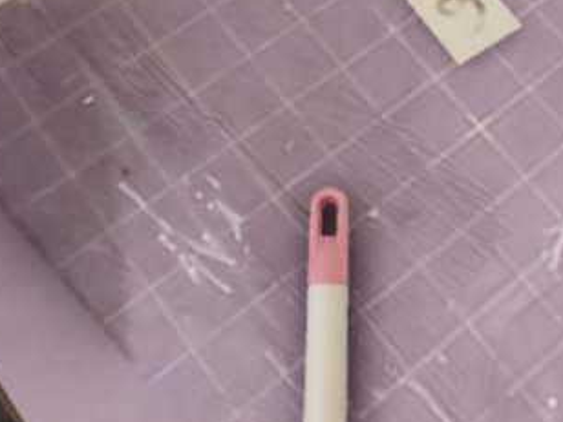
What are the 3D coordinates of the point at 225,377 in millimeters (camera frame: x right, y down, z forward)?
(-15, 54, 179)

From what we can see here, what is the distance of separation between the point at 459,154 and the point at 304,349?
0.09 m

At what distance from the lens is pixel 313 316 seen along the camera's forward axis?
0.549 feet

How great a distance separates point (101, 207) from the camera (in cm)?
20.1

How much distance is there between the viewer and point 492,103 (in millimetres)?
188

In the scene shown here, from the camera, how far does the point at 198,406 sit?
17.8cm

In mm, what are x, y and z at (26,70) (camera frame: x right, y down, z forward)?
(-90, -52, 219)

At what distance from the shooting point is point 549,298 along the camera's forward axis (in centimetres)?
16.7

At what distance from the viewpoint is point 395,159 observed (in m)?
0.19

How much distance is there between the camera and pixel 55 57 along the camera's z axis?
0.718ft

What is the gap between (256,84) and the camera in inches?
8.03

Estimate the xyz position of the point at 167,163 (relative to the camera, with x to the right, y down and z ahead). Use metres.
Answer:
(-0.037, -0.017, 0.201)

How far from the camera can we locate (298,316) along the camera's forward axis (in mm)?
180
